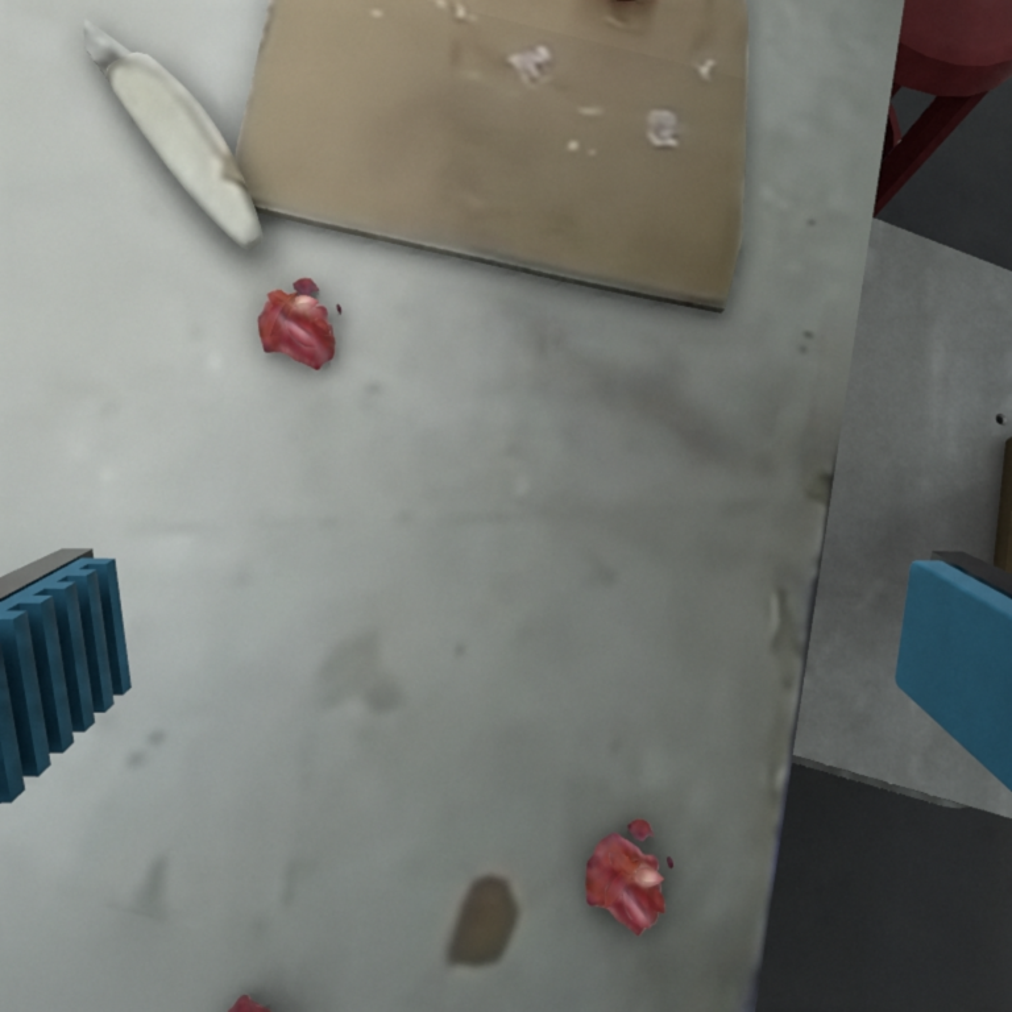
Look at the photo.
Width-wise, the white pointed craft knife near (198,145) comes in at 0.017 metres.
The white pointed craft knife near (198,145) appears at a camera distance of 0.198 metres.
